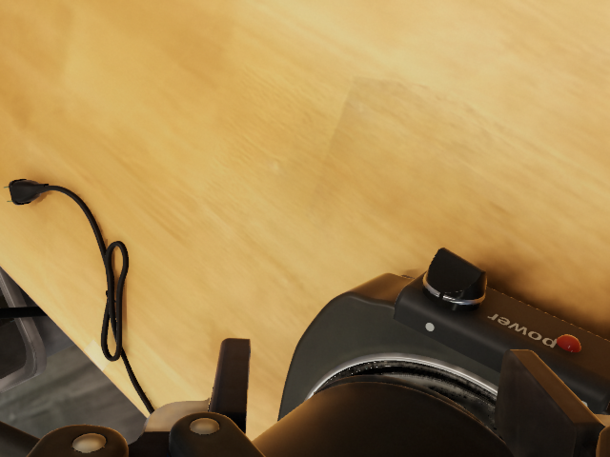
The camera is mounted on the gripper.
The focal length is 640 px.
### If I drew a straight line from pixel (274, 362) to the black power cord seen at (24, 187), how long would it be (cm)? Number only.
27.5

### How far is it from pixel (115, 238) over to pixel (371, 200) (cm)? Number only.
24.6

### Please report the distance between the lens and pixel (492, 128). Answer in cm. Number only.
31.8

